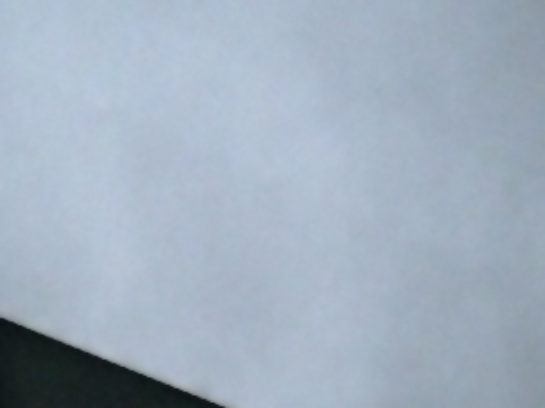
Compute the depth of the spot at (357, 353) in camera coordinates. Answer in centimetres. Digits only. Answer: 18.8
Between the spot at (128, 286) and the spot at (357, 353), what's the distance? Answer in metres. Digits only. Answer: 0.044
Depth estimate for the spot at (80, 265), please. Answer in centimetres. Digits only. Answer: 18.0
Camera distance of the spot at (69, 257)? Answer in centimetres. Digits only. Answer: 18.0
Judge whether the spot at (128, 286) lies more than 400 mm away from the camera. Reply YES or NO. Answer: NO
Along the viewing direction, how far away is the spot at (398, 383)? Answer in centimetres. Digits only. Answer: 19.0
